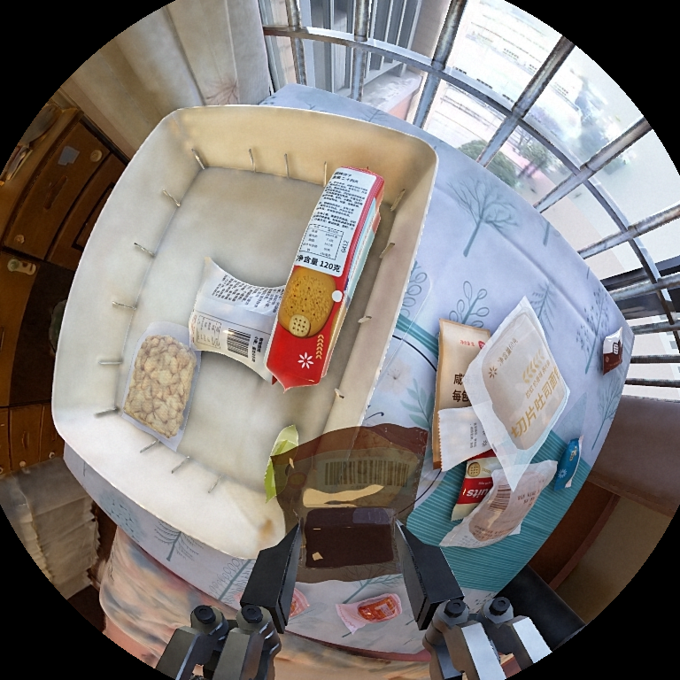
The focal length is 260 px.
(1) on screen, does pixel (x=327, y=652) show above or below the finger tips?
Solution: below
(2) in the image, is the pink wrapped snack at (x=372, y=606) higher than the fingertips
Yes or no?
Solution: no
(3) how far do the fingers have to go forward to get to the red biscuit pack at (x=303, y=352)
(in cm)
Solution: 5.2
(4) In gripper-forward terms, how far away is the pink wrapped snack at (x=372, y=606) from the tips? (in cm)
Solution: 8.4
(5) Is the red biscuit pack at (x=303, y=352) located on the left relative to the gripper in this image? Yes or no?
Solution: yes
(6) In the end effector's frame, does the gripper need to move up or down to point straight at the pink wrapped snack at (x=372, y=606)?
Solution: down
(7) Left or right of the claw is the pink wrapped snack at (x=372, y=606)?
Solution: right
